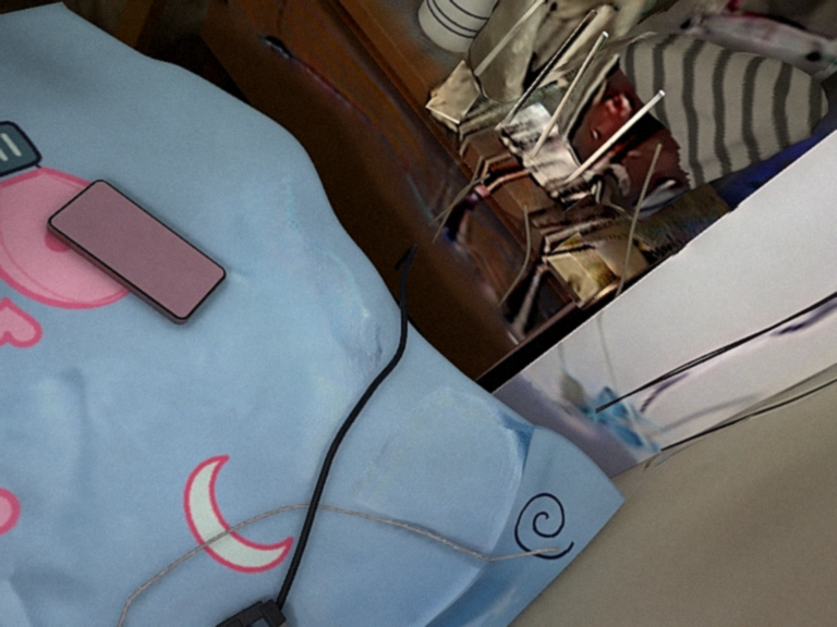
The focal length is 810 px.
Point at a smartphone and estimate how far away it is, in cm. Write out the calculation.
Location: (121, 224)
Opposite edges: (69, 201), (205, 301)
Span in pixels = sqrt((205 - 69)^2 + (301 - 201)^2) = 169 px
Physical span: about 14.1 cm
Distance from the camera = focal length * physical span / span in pixels = 810 * 14.1 / 169 = 67.6 cm
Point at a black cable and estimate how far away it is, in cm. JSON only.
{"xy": [275, 621], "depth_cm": 59.9}
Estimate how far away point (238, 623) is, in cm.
58.9
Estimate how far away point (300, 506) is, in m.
0.664
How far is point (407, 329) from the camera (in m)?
0.773
